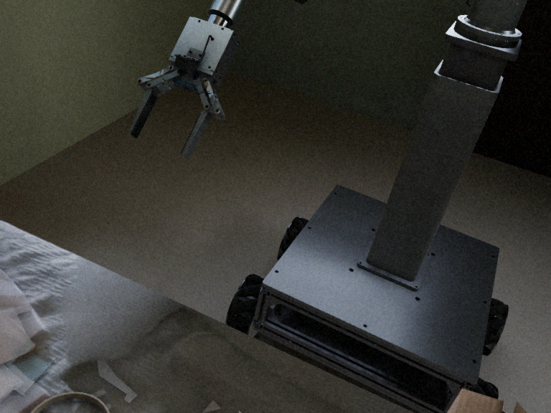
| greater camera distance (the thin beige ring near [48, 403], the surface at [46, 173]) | the surface at [46, 173] |
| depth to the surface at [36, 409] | 0.49m |
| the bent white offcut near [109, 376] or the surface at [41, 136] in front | the bent white offcut near [109, 376] |
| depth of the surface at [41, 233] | 1.77m |
